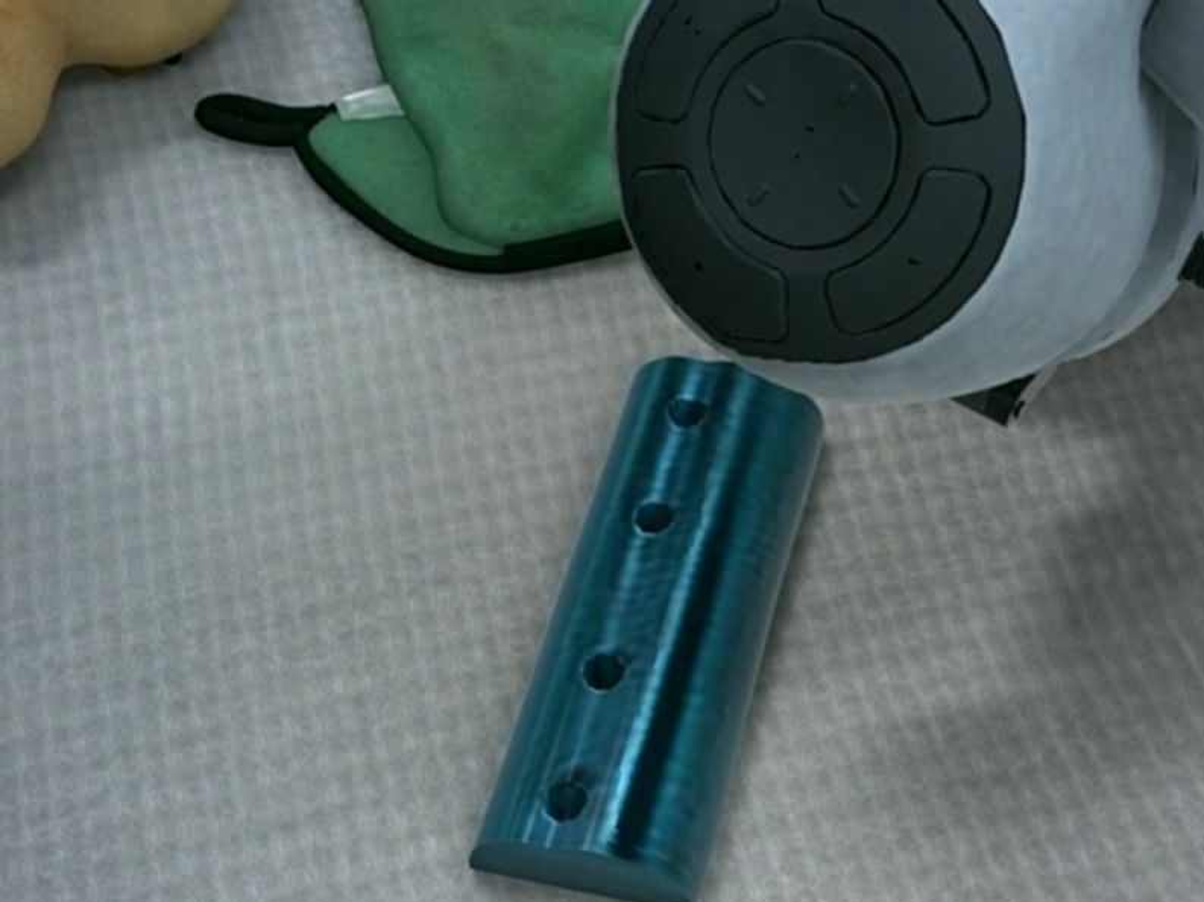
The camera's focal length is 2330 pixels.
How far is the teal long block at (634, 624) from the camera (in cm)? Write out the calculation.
Actual size ≈ 5.9 cm
Endpoints: (554, 601), (760, 661)
Size in pixels = sqrt((760 - 554)^2 + (661 - 601)^2) = 215 px
Depth = focal length * actual size / size in pixels = 2330 * 5.9 / 215 = 63.9 cm
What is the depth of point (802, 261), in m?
0.360
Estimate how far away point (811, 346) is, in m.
0.367
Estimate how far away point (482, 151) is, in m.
0.746
